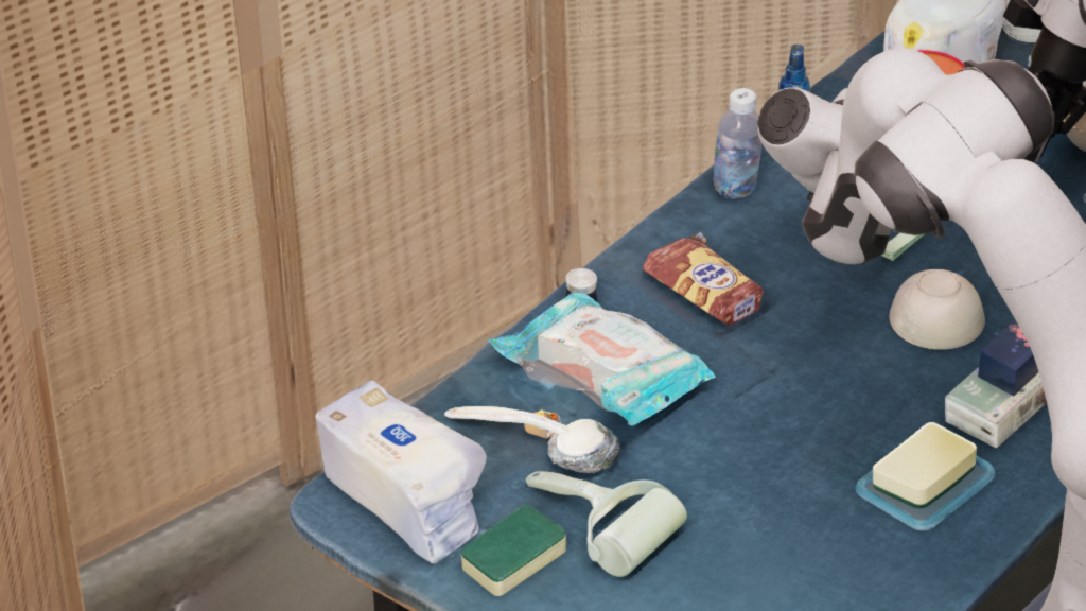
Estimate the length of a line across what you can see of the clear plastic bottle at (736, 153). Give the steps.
True size ≈ 5.7 cm
Edges: (715, 153), (760, 155)
Size in pixels = √((760 − 715)² + (155 − 153)²) = 45 px
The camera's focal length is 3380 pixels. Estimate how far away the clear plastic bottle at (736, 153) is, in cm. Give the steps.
Depth = focal length × true size ÷ size in pixels = 3380 × 5.7 ÷ 45 = 428.1 cm
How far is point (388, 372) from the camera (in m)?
5.078
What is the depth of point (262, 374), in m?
4.899
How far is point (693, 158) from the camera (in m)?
5.125
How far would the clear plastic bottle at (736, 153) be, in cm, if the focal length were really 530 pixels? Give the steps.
Depth = focal length × true size ÷ size in pixels = 530 × 5.7 ÷ 45 = 67.1 cm
